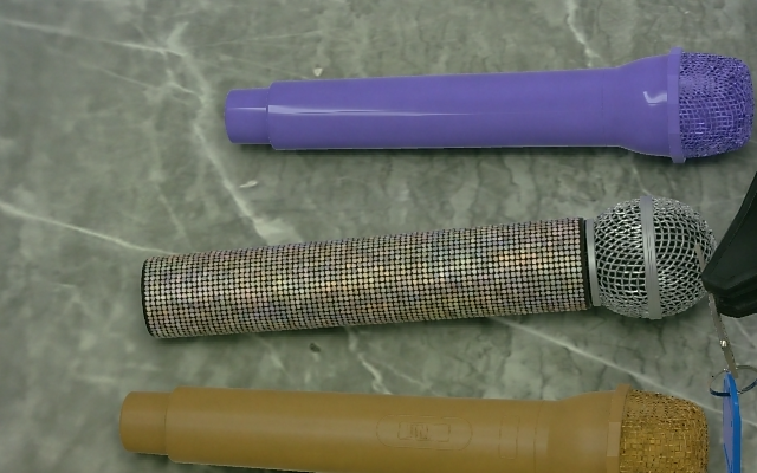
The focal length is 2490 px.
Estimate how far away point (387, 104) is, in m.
1.102
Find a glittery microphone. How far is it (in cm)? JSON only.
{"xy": [616, 247], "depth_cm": 101.0}
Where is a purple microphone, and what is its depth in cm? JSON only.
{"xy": [603, 108], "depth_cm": 108.1}
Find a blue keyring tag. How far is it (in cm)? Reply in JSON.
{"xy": [736, 420], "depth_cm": 84.2}
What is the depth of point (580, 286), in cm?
101.7
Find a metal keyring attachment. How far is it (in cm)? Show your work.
Pixel: (713, 310)
Opposite edges: (708, 291), (736, 379)
Size in the image = √((736 - 708)² + (379 - 291)²) = 92 px
Actual size ≈ 3.2 cm
Distance = focal length × actual size / size in the image = 2490 × 3.2 / 92 = 86.6 cm
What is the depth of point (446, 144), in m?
1.107
